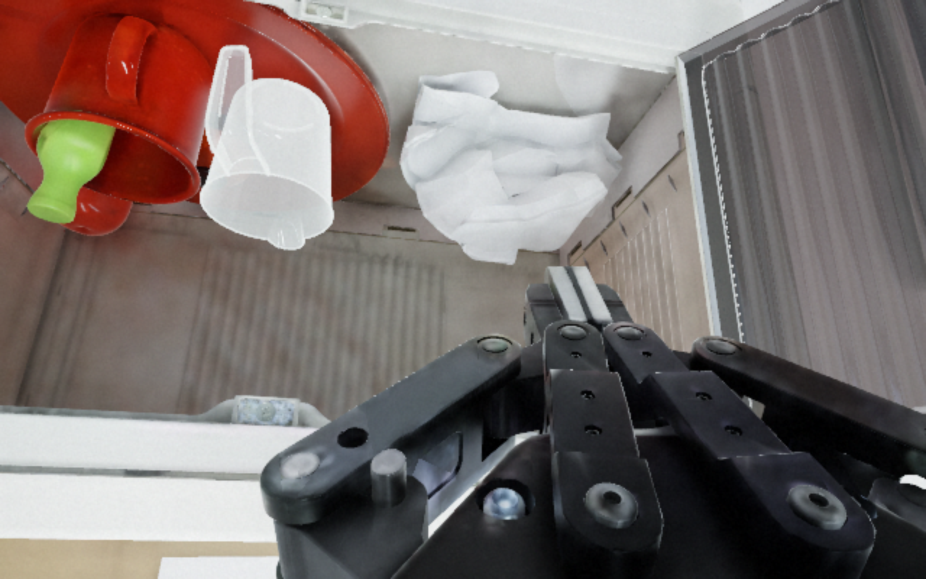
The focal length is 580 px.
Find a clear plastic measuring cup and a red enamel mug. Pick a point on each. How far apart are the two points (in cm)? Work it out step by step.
Clear plastic measuring cup: at (266, 149), depth ≈ 34.6 cm
Red enamel mug: at (148, 89), depth ≈ 31.9 cm
Offset across the image ≈ 6.3 cm
Depth offset = 34.6 − 31.9 = 2.7 cm
Total distance = √(offset across the image² + depth offset²) = √(6.3² + 2.7²) = 6.9 cm
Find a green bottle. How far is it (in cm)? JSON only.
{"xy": [68, 171], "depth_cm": 31.1}
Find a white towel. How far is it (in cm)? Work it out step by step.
Location: (483, 200)
Edge pixels: (405, 138), (598, 206)
Apparent size = √((598 − 405)² + (206 − 138)²) = 205 px
Actual size ≈ 13.6 cm
Distance from the camera = focal length × actual size ÷ apparent size = 580 × 13.6 ÷ 205 = 38.5 cm
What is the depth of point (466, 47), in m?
0.36
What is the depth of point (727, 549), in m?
0.08
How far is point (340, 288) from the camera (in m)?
0.53
